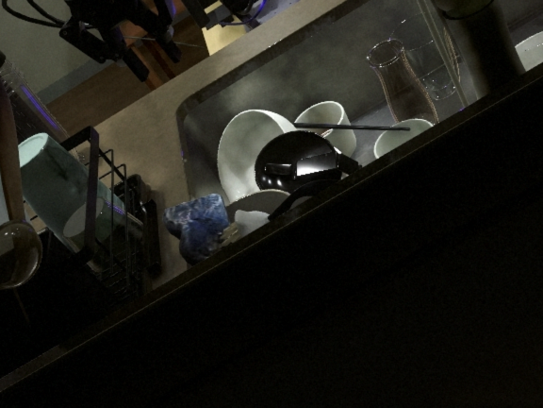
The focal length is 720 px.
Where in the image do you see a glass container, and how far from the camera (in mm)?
(395, 86), 993 mm

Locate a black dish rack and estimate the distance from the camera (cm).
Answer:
[127, 273], 76.4 cm

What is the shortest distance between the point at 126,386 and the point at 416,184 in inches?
12.42

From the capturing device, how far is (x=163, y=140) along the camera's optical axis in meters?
1.05

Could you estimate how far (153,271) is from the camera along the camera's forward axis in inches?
32.33

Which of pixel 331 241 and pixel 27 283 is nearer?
pixel 331 241

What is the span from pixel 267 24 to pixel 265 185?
17.24 inches

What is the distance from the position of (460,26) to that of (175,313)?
347 millimetres

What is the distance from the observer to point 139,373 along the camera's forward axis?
650 mm

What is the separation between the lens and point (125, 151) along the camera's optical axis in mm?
1089

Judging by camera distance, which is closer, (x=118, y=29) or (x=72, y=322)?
(x=72, y=322)

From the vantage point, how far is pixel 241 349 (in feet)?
2.16

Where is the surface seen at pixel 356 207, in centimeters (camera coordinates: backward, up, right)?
(-59.2, -0.3, 7.1)

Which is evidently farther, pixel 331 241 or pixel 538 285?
pixel 538 285

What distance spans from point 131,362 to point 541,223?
0.39 m

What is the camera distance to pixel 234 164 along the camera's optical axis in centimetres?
115.4

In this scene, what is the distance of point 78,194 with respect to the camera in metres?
0.87

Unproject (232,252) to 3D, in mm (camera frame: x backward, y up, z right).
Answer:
(-606, -41, -33)

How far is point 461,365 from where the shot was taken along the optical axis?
730 millimetres
